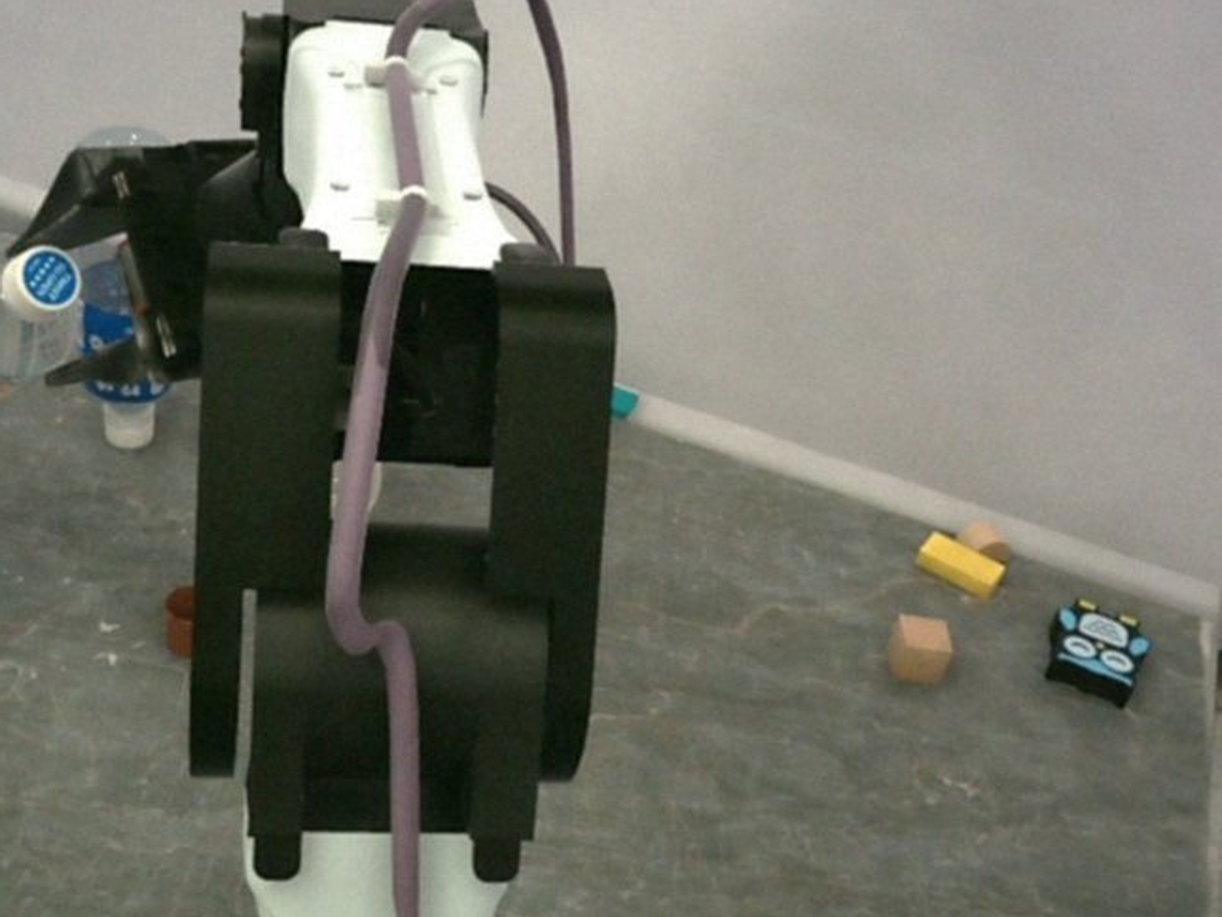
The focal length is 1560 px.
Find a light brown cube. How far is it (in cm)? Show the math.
Pixel: (927, 664)
Opposite edges: (915, 681), (924, 618)
Size in pixels = sqrt((924 - 915)^2 + (681 - 618)^2) = 64 px
True size ≈ 3.8 cm
Distance = focal length * true size / size in pixels = 1560 * 3.8 / 64 = 92.6 cm
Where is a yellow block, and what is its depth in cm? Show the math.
Pixel: (959, 563)
Opposite edges: (922, 546), (996, 583)
Size in pixels = sqrt((996 - 922)^2 + (583 - 546)^2) = 83 px
True size ≈ 5.1 cm
Distance = focal length * true size / size in pixels = 1560 * 5.1 / 83 = 95.9 cm
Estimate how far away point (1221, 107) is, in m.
0.882
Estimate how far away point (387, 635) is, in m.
0.341
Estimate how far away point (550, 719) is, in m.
0.355
